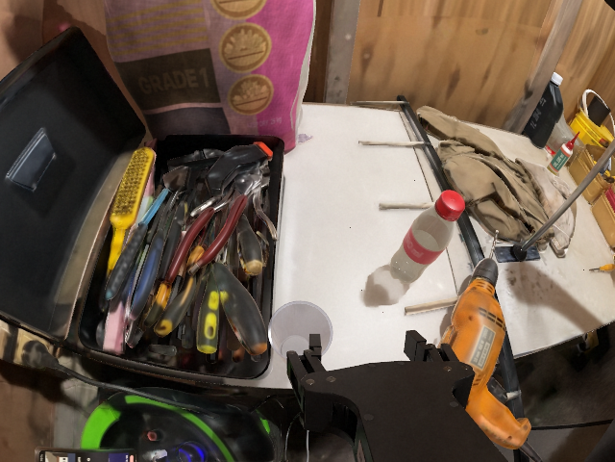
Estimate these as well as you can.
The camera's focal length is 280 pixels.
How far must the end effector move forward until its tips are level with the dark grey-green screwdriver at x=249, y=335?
approx. 5.6 cm
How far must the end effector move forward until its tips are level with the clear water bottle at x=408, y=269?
approx. 17.1 cm
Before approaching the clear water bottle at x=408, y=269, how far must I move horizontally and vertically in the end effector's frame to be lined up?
right: 9.6 cm, then up: 2.5 cm
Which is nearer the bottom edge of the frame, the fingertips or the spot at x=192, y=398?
the spot at x=192, y=398
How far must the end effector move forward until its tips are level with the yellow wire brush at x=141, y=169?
approx. 19.6 cm
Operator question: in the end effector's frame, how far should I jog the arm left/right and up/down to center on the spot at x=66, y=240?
left: 36.5 cm, then up: 6.4 cm
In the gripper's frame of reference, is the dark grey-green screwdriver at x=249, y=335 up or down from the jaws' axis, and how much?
down: 1.6 cm
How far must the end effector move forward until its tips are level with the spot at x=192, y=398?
approx. 8.9 cm
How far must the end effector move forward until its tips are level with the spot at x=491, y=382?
approx. 8.5 cm
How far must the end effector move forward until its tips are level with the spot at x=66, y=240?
approx. 10.7 cm
